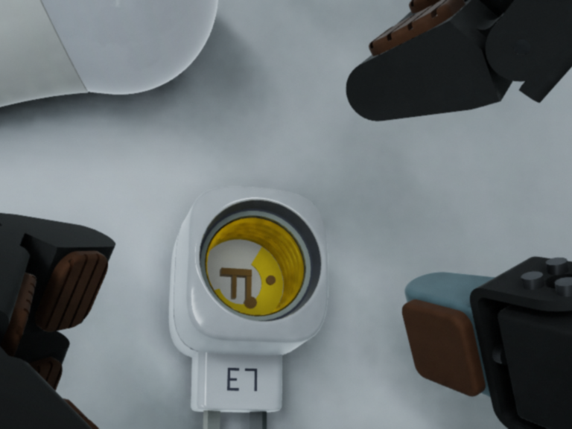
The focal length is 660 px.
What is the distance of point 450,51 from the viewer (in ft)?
0.37

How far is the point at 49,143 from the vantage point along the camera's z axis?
20.5 cm

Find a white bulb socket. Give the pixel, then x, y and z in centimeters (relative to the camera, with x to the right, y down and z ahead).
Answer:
[238, 312], at (-1.2, 2.5, 16.9)

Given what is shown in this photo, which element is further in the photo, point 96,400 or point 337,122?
point 337,122

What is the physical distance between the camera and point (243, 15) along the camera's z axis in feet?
0.79

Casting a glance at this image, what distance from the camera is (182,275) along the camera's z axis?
0.560ft

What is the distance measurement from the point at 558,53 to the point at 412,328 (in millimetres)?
67

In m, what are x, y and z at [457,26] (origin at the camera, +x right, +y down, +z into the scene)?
(0.028, -0.031, 0.110)

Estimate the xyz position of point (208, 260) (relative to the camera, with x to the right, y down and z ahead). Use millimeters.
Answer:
(-23, 13, 192)

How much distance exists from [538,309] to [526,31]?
1.87 inches

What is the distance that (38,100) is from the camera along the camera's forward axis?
20.9 centimetres

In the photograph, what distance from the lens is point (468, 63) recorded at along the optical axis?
11.1 centimetres

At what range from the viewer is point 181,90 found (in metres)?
0.22

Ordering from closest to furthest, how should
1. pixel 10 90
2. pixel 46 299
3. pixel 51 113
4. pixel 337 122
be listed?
pixel 46 299
pixel 10 90
pixel 51 113
pixel 337 122

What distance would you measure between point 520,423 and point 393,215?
4.14 inches

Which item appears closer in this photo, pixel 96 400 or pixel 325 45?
pixel 96 400

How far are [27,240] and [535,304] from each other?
95mm

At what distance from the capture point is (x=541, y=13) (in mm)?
102
